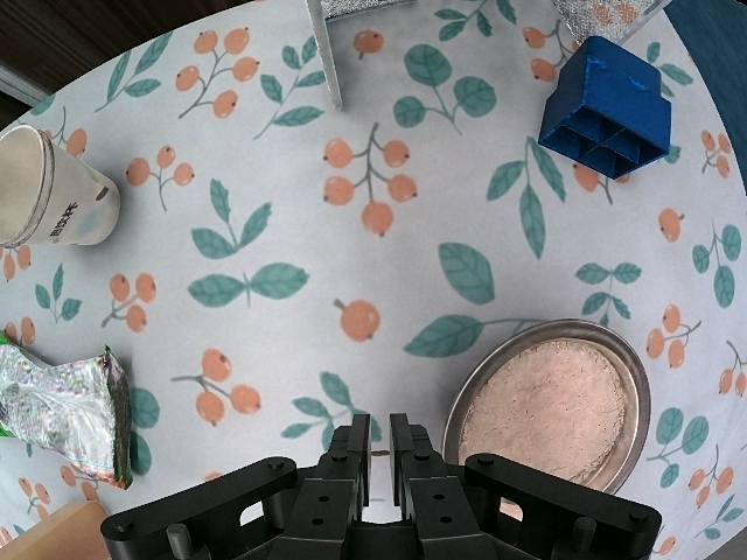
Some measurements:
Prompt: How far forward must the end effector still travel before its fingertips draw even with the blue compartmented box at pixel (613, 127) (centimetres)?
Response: 4.3 cm

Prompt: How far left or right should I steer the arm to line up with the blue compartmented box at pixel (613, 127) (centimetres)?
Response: right by 13.5 cm

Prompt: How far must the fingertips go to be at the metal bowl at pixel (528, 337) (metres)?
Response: 0.095 m

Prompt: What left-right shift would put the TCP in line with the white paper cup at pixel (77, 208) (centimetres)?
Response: left by 17.8 cm

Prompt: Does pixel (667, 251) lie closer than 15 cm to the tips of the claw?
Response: nope

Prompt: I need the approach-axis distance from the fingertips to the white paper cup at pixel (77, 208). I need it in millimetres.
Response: 37 mm

